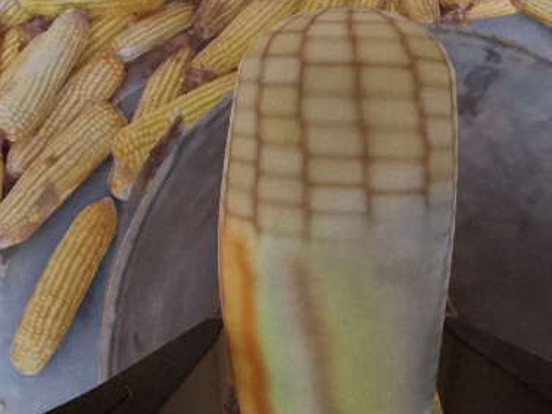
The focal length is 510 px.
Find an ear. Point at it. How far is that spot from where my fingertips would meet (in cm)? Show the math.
Where the fingertips would meet: pixel (322, 342), depth ≈ 10.8 cm
Ear: pixel (308, 374), depth ≈ 8.7 cm
Ahead = object depth - fingertip depth = 8.7 - 10.8 = -2.1 cm
Right of the fingertips ≈ -0.4 cm
Down from the fingertips ≈ 0.1 cm
Straight-line distance = sqrt(ahead^2 + right^2 + down^2) = sqrt((-2.1)^2 + (-0.4)^2 + 0.1^2) = 2.1 cm
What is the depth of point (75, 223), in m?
0.49
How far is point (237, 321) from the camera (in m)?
0.09
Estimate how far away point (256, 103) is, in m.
0.08
